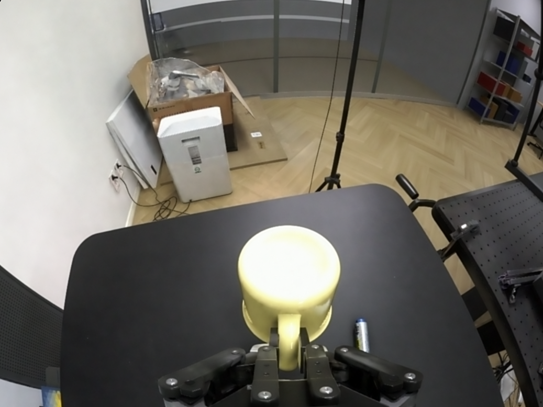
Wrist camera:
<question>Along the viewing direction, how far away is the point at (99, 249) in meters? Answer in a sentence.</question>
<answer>The distance between the lens and the point at (99, 249) is 0.387 m.</answer>
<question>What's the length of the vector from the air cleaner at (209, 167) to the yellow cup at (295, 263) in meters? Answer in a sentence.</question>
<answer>A string stretched from the air cleaner at (209, 167) to the yellow cup at (295, 263) would measure 1.224 m.</answer>
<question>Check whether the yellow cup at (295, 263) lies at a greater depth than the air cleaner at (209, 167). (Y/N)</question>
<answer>N</answer>
